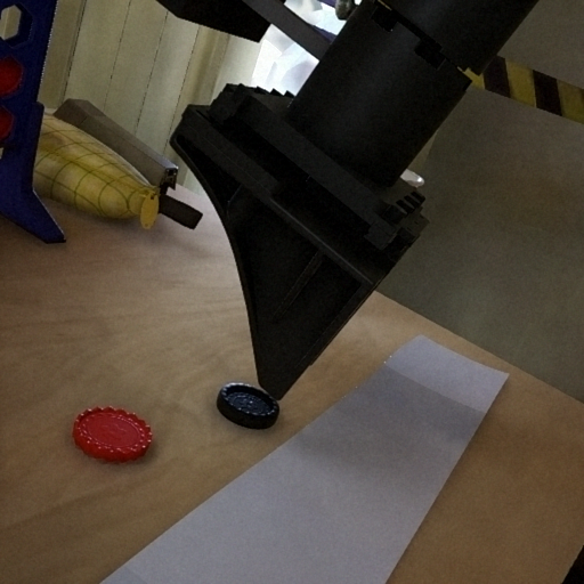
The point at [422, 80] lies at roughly 26cm from the camera.
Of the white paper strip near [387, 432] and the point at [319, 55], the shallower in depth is the point at [319, 55].
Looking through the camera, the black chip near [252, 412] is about 34cm away.
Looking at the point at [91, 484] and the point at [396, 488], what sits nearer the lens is the point at [91, 484].
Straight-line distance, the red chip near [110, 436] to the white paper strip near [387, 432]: 16cm.
